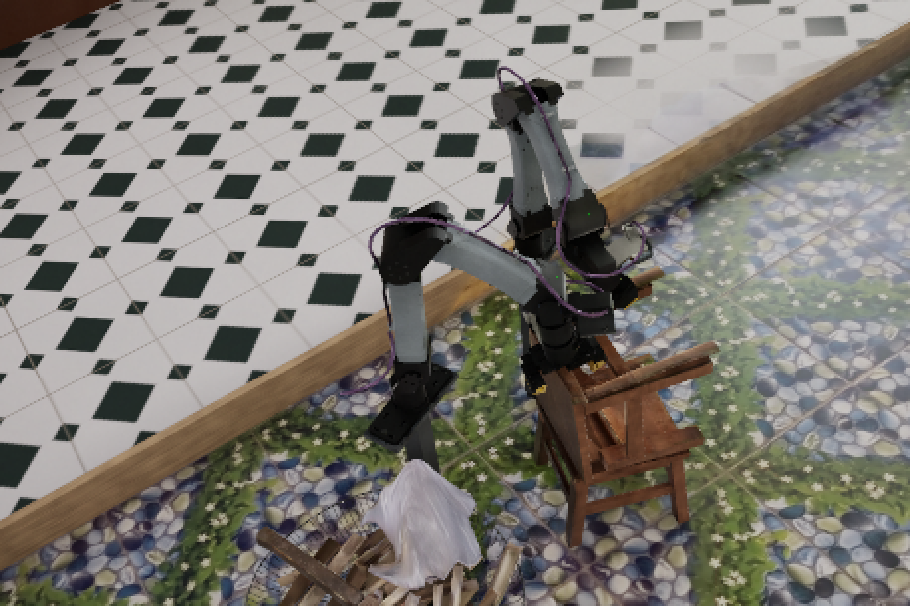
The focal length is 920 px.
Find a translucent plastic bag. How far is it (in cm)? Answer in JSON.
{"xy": [412, 525], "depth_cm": 165.0}
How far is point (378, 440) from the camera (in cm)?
170.2
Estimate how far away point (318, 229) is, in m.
2.672
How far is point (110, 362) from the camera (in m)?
2.426
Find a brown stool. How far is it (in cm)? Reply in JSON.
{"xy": [674, 469], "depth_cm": 187.6}
